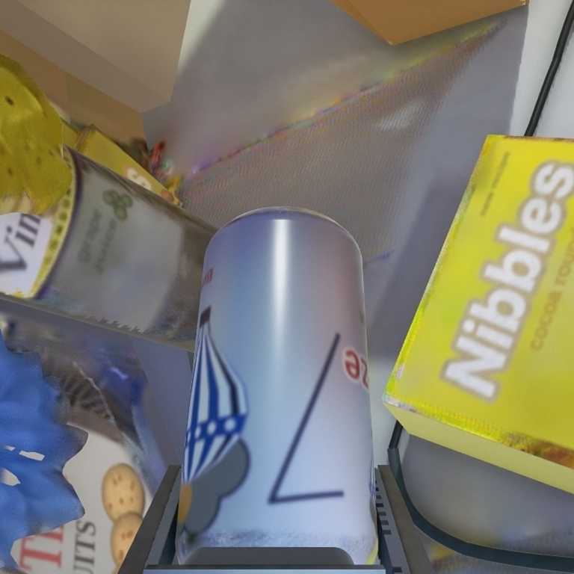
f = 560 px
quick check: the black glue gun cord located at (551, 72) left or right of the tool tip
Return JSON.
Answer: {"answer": "right"}
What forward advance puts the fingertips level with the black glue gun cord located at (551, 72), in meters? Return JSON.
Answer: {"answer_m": 0.13}
